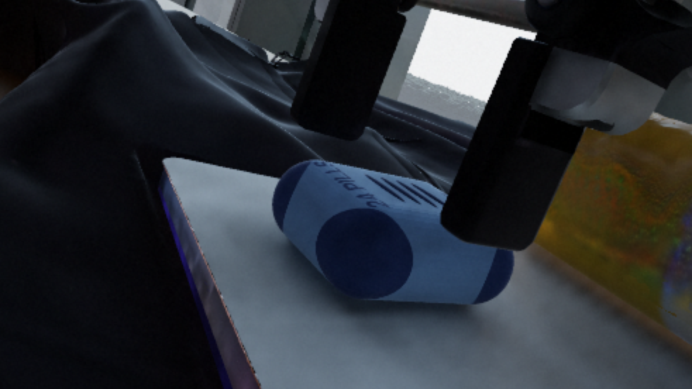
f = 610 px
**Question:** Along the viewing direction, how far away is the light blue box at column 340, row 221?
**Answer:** Maybe 12.3 centimeters.

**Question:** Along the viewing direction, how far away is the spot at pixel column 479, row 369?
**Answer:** Maybe 12.1 centimeters.

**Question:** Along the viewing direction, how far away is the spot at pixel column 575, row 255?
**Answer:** Maybe 19.8 centimeters.

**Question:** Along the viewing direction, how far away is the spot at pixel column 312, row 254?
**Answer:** Maybe 13.0 centimeters.

